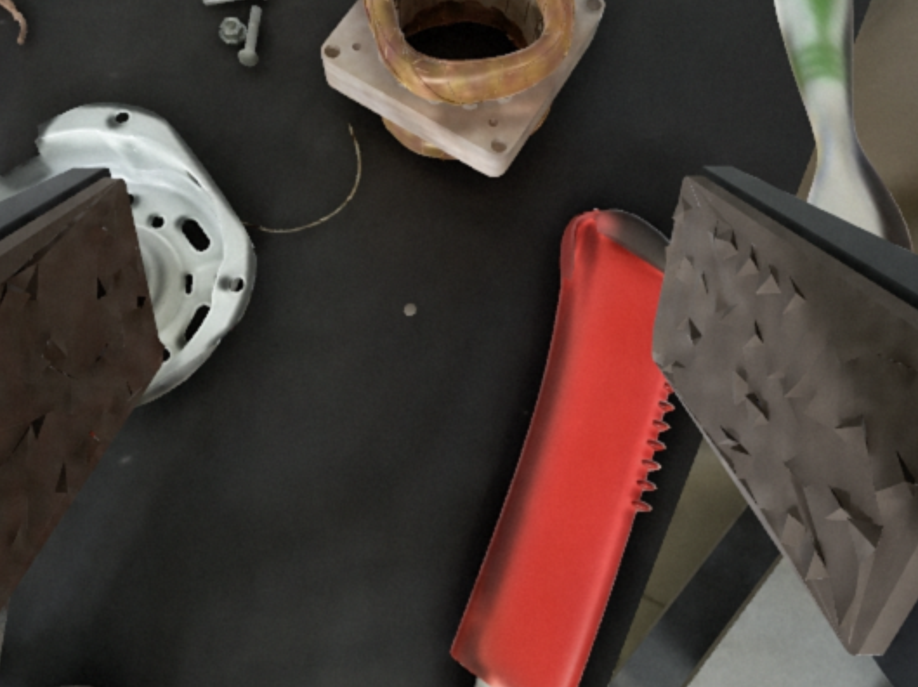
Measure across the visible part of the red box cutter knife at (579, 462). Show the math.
Real size ≈ 3.7 cm
Edges: (522, 447), (652, 482)
Size in the image = √((652 - 522)² + (482 - 447)²) = 135 px
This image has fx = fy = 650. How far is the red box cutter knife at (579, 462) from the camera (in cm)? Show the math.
Depth = focal length · real size / size in the image = 650 · 3.7 / 135 = 17.8 cm
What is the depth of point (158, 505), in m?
0.187
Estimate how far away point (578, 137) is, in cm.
22.5
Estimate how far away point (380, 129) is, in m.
0.223
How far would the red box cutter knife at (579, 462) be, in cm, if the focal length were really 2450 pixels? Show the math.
Depth = focal length · real size / size in the image = 2450 · 3.7 / 135 = 67.1 cm
